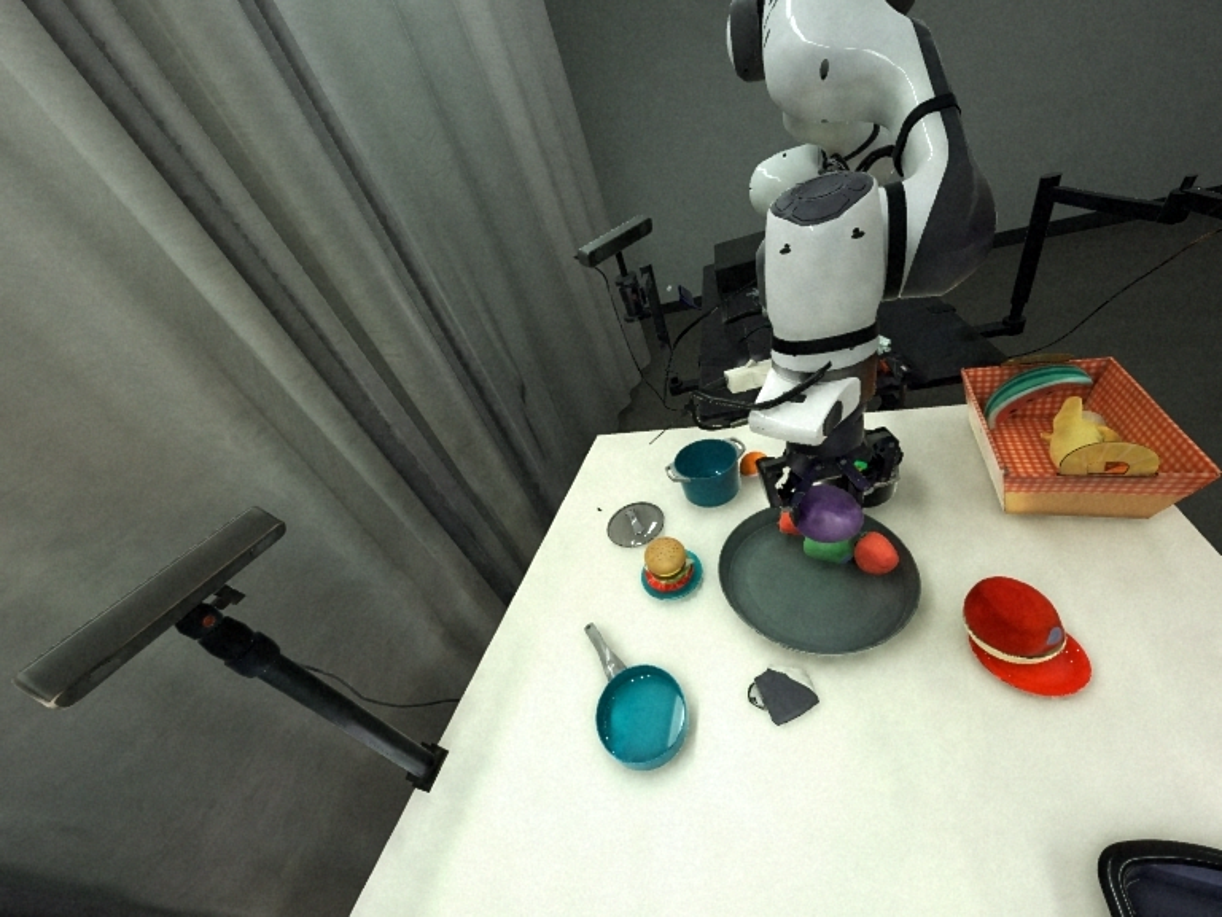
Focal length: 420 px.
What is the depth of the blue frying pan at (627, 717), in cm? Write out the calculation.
Actual span ≈ 10.7 cm
Opposite edges: (598, 699), (680, 689)
Span in pixels = √((680 - 598)² + (699 - 689)²) = 83 px
Depth = focal length · actual span / span in pixels = 420 · 10.7 / 83 = 54.1 cm
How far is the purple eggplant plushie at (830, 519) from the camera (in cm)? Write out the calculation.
Actual span ≈ 6.7 cm
Opposite edges: (827, 542), (835, 485)
Span in pixels = √((835 - 827)² + (542 - 485)²) = 58 px
Depth = focal length · actual span / span in pixels = 420 · 6.7 / 58 = 48.5 cm
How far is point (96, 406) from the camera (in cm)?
68.1
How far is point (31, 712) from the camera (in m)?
0.594
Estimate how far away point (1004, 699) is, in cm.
44.1
